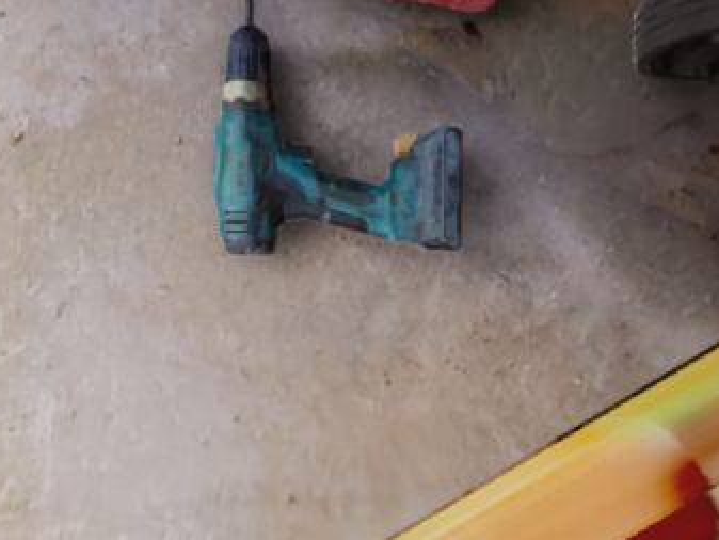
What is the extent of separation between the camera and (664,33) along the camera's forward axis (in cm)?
49.4

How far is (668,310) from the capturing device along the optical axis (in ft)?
1.970

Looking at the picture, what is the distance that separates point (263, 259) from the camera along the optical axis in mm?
580

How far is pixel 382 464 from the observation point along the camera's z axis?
0.583 m

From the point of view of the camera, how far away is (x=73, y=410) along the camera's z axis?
0.567 metres

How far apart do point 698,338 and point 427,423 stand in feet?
0.818

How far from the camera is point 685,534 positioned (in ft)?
0.989

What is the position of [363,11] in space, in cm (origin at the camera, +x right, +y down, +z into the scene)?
(0.0, -23.0, 59.0)

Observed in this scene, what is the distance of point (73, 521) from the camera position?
565 millimetres

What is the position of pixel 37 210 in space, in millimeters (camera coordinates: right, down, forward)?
(-291, -53, 569)

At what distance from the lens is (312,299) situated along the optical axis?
0.582 metres

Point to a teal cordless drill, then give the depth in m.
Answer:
(274, 182), 0.534 m

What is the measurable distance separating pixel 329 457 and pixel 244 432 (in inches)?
3.10
